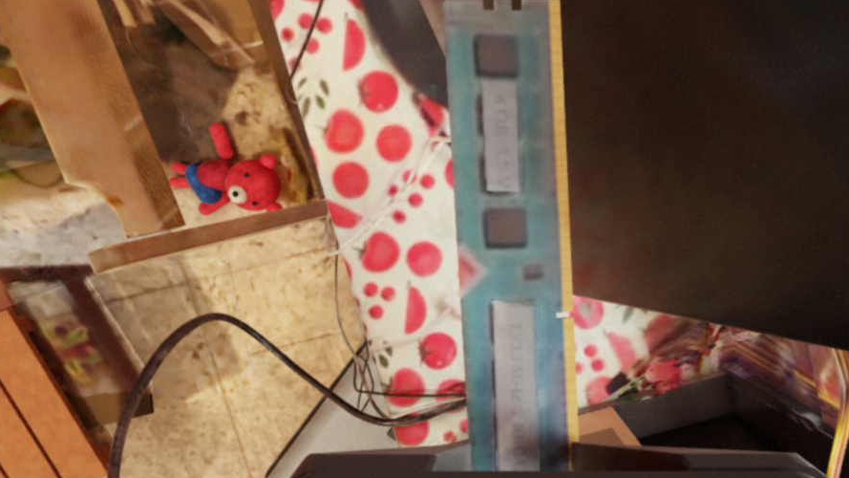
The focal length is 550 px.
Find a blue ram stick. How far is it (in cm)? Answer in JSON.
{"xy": [488, 123], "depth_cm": 13.4}
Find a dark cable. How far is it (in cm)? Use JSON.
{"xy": [118, 441], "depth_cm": 39.8}
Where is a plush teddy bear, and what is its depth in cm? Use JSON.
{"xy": [257, 175], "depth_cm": 112.2}
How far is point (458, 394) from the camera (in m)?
0.523
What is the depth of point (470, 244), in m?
0.136
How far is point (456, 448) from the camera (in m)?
0.101
